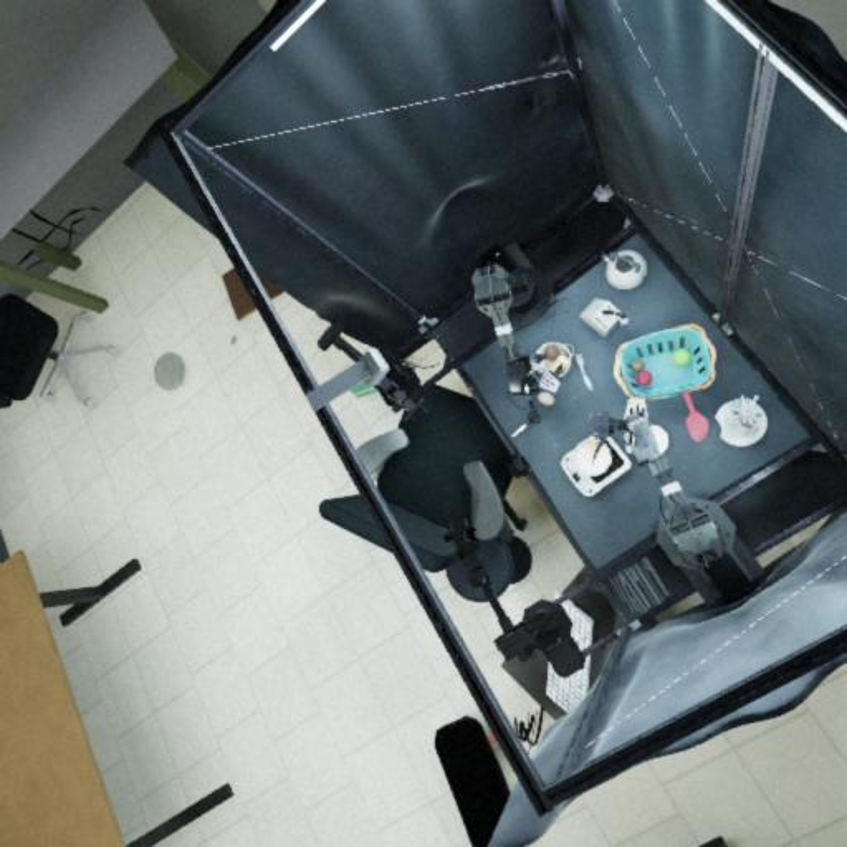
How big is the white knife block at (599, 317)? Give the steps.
Actual size ≈ 10.7 cm
Edges: (590, 327), (613, 304)
Apparent size = √((613 - 590)² + (327 - 304)²) = 33 px
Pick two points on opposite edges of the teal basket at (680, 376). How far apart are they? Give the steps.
Actual size ≈ 20.3 cm
Edges: (657, 332), (673, 396)
Apparent size = √((673 - 657)² + (396 - 332)²) = 66 px
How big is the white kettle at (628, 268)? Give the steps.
Actual size ≈ 12.6 cm
Edges: (605, 274), (646, 264)
Apparent size = √((646 - 605)² + (274 - 264)²) = 42 px
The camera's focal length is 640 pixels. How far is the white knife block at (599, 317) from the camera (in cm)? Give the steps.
Distance from the camera = focal length × actual size / apparent size = 640 × 10.7 / 33 = 207.5 cm
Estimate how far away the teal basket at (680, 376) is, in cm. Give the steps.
Distance from the camera = focal length × actual size / apparent size = 640 × 20.3 / 66 = 196.8 cm
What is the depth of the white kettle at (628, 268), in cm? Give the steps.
Distance from the camera = focal length × actual size / apparent size = 640 × 12.6 / 42 = 192.0 cm
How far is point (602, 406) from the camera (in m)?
2.055
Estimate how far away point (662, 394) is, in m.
1.870
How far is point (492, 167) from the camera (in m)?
1.754
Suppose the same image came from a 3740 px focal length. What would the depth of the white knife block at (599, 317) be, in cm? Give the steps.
Distance from the camera = focal length × actual size / apparent size = 3740 × 10.7 / 33 = 1212.7 cm
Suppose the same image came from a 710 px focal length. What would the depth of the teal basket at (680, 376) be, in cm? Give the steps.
Distance from the camera = focal length × actual size / apparent size = 710 × 20.3 / 66 = 218.4 cm
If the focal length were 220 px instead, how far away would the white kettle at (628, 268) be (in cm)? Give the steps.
Distance from the camera = focal length × actual size / apparent size = 220 × 12.6 / 42 = 66.0 cm
